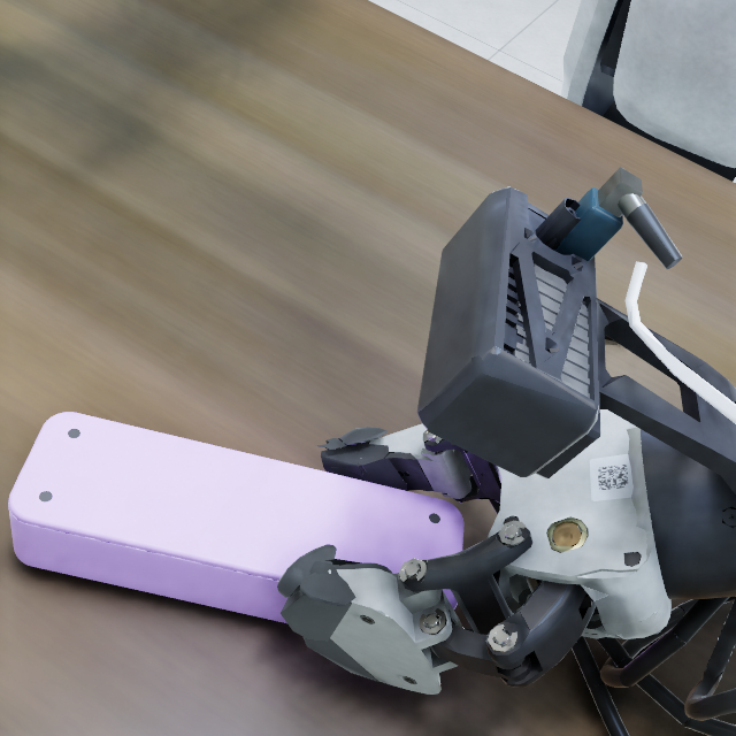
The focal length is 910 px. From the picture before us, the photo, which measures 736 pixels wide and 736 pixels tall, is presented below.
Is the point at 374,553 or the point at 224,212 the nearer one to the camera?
the point at 374,553

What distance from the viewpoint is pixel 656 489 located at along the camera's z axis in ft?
0.88

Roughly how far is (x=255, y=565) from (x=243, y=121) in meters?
0.32

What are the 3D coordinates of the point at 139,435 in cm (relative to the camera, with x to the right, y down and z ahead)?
(-8.4, 2.5, 33.4)

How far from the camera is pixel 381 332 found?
1.489ft

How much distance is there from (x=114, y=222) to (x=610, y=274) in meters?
0.28

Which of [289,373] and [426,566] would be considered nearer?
[426,566]

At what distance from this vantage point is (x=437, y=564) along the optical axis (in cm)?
27.6

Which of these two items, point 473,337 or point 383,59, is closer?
point 473,337

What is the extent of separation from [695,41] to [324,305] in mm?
358

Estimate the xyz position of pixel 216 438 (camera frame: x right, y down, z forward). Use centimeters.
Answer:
(-6.5, 3.0, 38.8)

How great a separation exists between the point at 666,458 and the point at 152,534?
6.66 inches

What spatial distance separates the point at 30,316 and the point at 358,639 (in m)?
0.22

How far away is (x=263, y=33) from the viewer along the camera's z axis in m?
0.62

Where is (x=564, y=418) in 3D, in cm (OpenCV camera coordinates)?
(4.3, 1.1, 19.7)

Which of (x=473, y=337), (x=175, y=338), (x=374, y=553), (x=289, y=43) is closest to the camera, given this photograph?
(x=473, y=337)

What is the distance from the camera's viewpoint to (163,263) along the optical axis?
45.2cm

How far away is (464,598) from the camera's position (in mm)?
279

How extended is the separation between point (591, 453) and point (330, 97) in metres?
0.37

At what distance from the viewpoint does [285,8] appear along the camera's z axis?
0.65 metres

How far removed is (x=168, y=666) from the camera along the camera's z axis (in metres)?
0.32

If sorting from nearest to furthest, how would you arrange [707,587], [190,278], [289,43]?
[707,587] < [190,278] < [289,43]

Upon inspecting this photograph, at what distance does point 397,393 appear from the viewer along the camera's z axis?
1.407 ft
